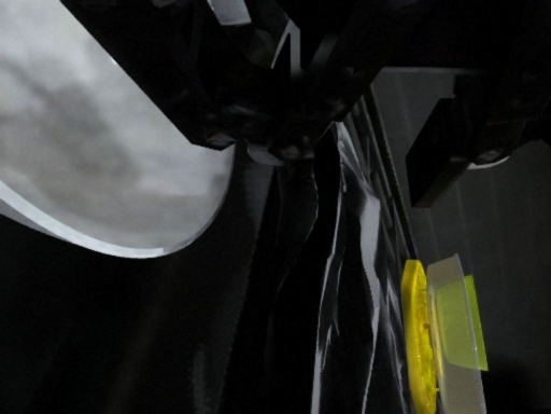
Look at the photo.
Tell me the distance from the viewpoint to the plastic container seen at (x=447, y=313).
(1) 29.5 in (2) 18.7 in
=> 2
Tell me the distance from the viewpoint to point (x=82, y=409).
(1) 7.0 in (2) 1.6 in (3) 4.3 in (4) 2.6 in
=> 1
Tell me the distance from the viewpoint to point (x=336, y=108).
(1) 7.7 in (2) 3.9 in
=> 2
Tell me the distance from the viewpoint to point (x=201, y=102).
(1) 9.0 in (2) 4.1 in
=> 2
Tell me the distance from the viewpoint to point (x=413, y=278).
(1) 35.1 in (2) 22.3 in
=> 2
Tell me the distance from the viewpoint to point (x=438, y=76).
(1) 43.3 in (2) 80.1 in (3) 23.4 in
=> 3
